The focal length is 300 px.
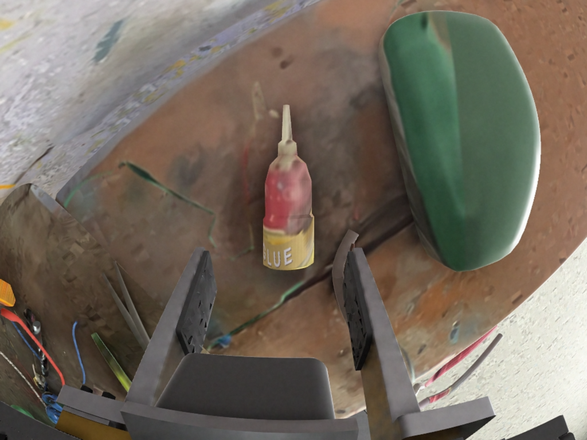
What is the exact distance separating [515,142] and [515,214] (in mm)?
47

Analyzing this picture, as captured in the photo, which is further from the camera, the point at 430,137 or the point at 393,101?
the point at 393,101

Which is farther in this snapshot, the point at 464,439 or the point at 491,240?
the point at 491,240

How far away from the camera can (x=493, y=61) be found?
13.5cm

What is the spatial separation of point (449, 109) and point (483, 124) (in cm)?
2.2

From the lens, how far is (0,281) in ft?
0.62

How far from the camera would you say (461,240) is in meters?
0.17

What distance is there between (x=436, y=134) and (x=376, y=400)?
5.61 inches

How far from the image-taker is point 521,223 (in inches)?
6.17

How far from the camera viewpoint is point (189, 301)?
97 mm

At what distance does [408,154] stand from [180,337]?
167mm

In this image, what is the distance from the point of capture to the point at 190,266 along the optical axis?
0.368 ft

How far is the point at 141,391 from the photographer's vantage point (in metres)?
0.07

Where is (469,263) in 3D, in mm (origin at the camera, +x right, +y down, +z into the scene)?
(117, 29, 174)

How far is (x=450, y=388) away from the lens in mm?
262

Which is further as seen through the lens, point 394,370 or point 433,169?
point 433,169

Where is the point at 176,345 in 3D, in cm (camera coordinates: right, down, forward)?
(-3.8, 4.1, 8.6)
